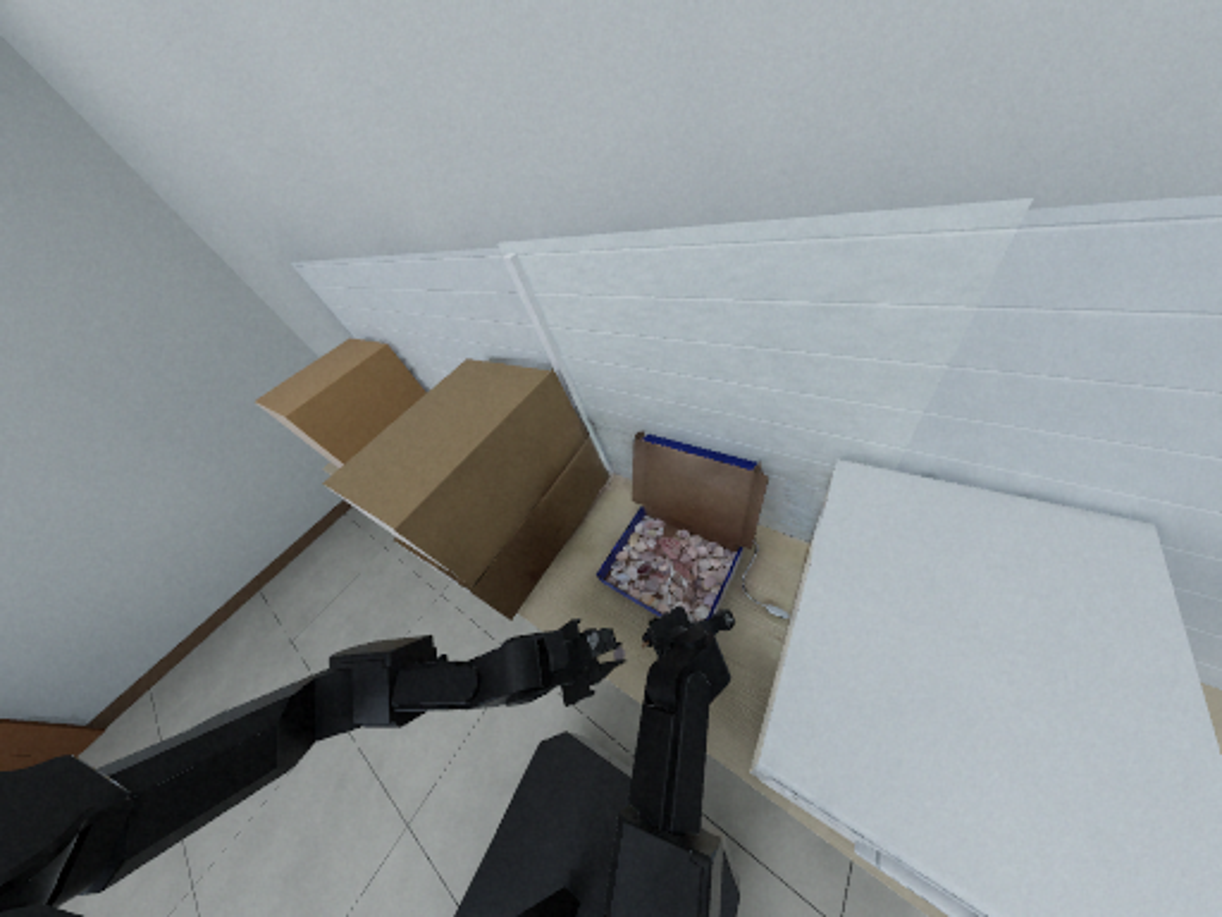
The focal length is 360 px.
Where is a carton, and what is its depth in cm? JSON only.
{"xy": [480, 411], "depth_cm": 77.4}
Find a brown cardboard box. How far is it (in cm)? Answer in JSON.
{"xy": [533, 545], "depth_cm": 86.9}
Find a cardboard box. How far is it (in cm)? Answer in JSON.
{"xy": [667, 478], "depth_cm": 85.6}
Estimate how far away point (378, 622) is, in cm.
183.2
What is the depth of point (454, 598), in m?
1.809
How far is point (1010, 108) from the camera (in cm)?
27.2
